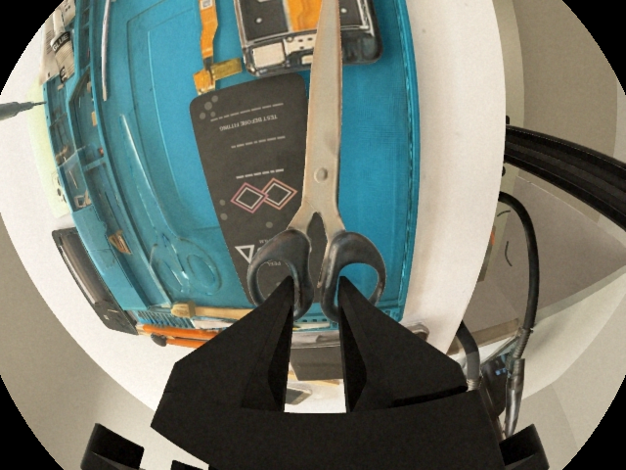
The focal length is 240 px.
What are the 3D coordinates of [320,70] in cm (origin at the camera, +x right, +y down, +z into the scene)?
(0.3, -5.6, 6.7)

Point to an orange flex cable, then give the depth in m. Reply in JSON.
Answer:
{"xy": [208, 76], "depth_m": 0.106}

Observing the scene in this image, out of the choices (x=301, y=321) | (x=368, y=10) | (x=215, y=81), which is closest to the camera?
(x=368, y=10)

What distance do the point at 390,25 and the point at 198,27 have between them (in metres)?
0.112

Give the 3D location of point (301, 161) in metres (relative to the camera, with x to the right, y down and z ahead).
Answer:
(-0.006, -0.042, 0.131)

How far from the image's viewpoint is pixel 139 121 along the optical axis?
0.387 feet

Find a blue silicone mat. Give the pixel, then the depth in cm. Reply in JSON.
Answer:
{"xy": [151, 258], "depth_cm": 17.4}

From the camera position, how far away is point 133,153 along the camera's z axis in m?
0.129

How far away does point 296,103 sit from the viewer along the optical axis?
115 millimetres

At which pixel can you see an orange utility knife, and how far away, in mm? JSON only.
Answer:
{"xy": [159, 336], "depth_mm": 212}

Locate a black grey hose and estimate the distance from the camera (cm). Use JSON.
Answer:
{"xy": [467, 341], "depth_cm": 22.4}

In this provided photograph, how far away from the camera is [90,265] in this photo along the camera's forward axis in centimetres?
18.5

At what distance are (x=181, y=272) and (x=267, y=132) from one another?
5.41 inches

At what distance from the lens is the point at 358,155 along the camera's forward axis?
130 millimetres

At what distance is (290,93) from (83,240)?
0.775 feet

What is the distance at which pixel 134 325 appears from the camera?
0.229 meters

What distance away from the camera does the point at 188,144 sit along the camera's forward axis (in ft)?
0.419

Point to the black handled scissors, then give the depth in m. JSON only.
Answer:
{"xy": [323, 142], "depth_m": 0.080}

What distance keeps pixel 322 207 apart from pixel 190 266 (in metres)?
0.139

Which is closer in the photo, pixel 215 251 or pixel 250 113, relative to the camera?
pixel 250 113

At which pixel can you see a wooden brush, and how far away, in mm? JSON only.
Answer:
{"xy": [180, 309], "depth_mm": 187}

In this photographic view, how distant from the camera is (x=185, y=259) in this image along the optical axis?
172 mm
